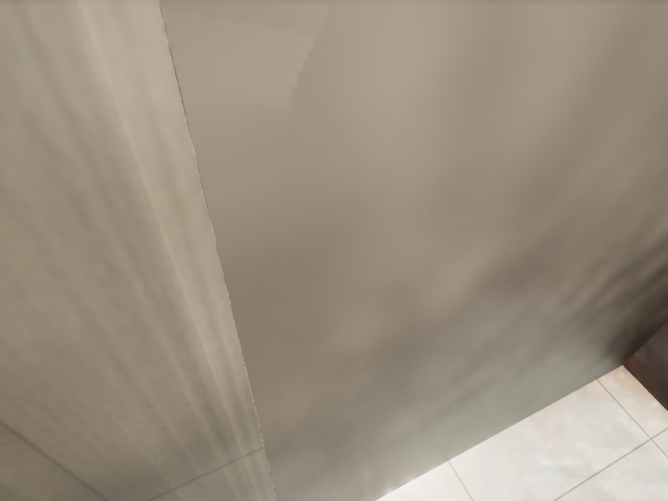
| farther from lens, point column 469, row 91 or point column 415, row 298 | point column 415, row 298 |
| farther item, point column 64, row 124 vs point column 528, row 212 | point column 528, row 212 |
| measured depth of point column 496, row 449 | 133.1 centimeters |
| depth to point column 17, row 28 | 16.8 centimeters |
